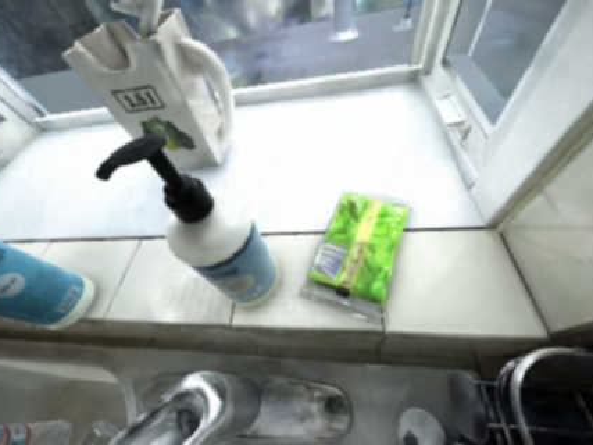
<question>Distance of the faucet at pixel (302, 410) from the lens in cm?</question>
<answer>25.9 cm</answer>
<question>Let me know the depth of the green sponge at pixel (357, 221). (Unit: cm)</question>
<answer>27.4 cm</answer>
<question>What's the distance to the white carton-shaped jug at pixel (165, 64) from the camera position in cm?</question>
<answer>26.4 cm</answer>
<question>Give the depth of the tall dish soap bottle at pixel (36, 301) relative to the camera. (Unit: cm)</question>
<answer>23.3 cm</answer>
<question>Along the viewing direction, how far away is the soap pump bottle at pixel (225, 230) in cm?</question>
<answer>16.3 cm</answer>
